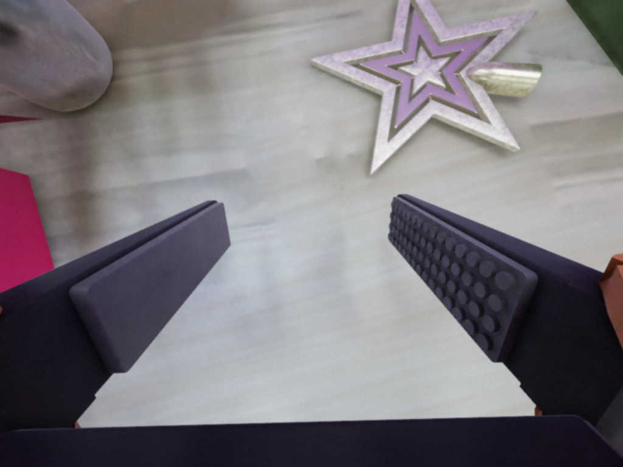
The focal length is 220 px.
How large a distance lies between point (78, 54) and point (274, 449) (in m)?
0.234

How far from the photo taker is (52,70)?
137 mm

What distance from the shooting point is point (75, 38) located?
0.140m

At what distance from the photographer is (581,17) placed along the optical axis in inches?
6.18

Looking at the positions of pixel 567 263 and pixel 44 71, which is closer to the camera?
pixel 567 263

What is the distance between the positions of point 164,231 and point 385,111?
0.152m

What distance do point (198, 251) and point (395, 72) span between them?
0.170 meters

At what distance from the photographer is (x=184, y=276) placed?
6.4 centimetres

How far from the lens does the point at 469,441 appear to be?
16 mm

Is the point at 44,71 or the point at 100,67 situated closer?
the point at 44,71

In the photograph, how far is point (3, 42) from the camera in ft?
0.393

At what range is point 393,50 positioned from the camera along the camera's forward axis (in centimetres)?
15.3

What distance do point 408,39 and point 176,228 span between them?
19.2 cm

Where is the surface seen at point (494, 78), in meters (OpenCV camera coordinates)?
(0.117, -0.099, 0.142)

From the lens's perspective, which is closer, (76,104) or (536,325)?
(536,325)

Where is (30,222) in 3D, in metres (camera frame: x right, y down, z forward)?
(-0.197, -0.008, 0.156)

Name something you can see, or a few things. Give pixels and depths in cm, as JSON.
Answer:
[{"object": "star tree topper", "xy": [470, 87], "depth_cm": 14.7}]

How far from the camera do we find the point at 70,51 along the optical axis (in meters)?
0.139
